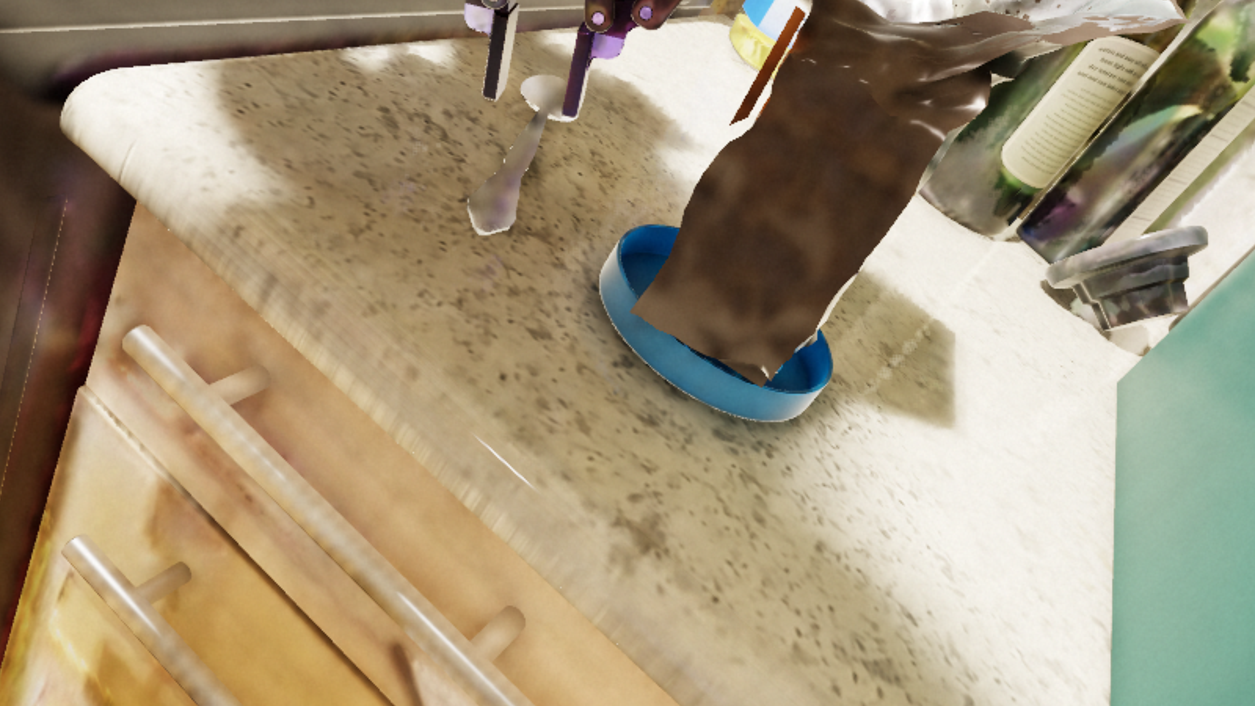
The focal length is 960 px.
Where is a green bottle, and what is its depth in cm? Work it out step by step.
Pixel: (1117, 176)
Edges: (1171, 51), (1248, 123)
Size in the image = √((1248 - 1171)² + (123 - 51)²) = 105 px
Physical size ≈ 6.9 cm
Depth = focal length · physical size / size in the image = 960 · 6.9 / 105 = 63.1 cm
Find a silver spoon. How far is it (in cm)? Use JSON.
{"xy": [549, 96], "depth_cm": 48.4}
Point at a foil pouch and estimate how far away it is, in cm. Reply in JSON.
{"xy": [888, 96], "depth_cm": 27.7}
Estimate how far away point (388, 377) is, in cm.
28.1
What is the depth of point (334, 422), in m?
0.342
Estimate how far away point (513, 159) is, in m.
0.392
